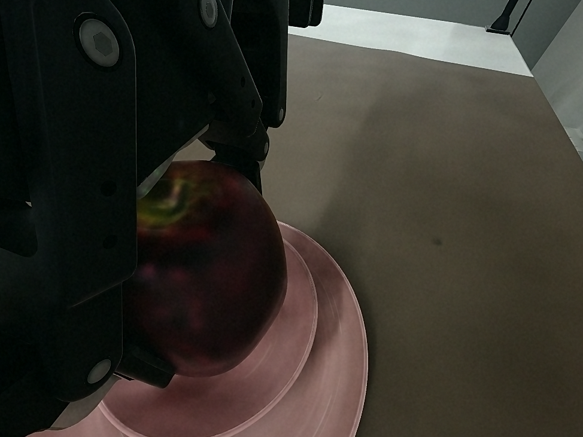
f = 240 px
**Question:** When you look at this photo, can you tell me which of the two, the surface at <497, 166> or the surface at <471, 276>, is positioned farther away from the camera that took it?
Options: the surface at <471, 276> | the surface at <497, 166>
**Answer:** the surface at <497, 166>

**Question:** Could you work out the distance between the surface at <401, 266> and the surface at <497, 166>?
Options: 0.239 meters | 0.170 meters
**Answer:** 0.239 meters

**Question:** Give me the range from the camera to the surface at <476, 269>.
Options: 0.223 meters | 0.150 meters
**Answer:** 0.223 meters

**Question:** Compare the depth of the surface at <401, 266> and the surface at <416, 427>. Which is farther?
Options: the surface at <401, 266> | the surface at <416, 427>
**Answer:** the surface at <401, 266>

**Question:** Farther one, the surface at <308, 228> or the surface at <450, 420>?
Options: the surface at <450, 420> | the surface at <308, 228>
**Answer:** the surface at <308, 228>

